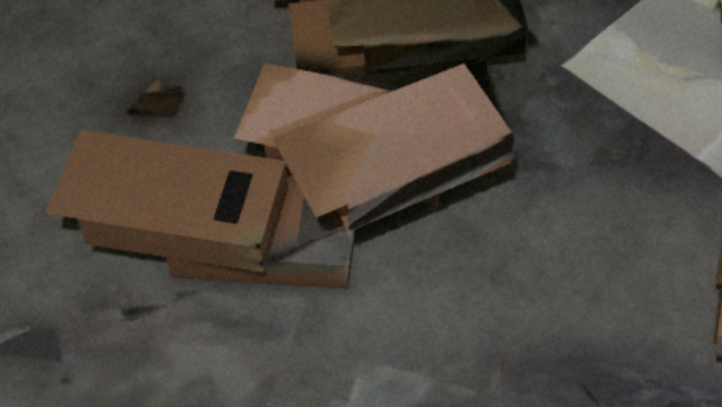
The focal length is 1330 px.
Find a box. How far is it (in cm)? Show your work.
Pixel: (134, 174)
Edges: (58, 182), (280, 217)
Span in the image = sqrt((280 - 58)**2 + (217 - 182)**2) = 225 px
True span ~ 27.8 cm
Distance = focal length * true span / span in the image = 1330 * 27.8 / 225 = 164.3 cm
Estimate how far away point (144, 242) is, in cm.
164.3
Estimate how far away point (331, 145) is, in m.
1.633
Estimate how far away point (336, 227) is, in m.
1.697
